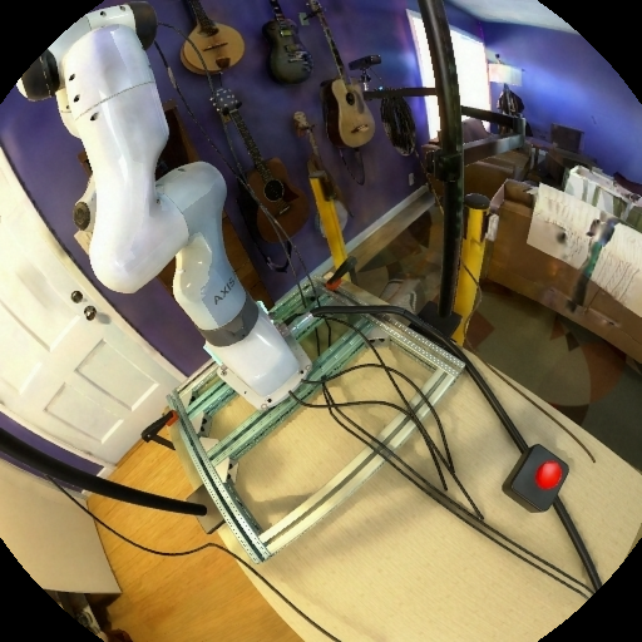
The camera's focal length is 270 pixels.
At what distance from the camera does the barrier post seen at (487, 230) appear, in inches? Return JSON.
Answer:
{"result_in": 20.9}
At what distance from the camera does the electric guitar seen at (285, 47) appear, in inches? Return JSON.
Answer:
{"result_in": 33.6}
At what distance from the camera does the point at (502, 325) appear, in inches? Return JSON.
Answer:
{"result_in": 53.9}
